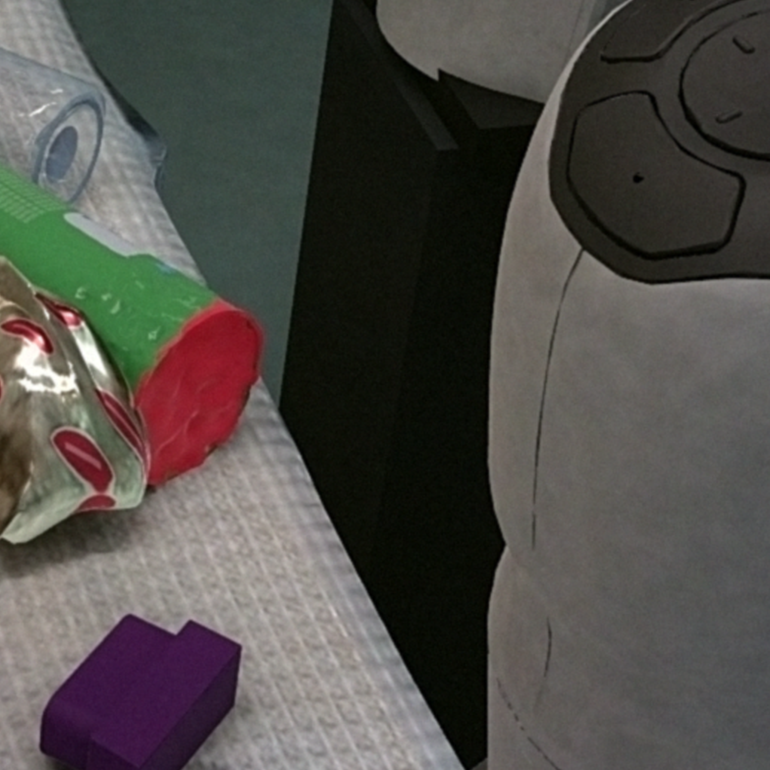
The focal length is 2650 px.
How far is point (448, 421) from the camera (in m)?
1.224
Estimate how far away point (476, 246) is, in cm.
116.8
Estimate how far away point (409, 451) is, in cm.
122.8
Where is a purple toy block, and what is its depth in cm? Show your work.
Position in the image: (141, 732)
Edge pixels: (85, 658), (197, 750)
Size in pixels = √((197 - 85)² + (750 - 658)²) = 145 px
Physical size ≈ 4.5 cm
Distance = focal length × physical size / size in pixels = 2650 × 4.5 / 145 = 82.2 cm
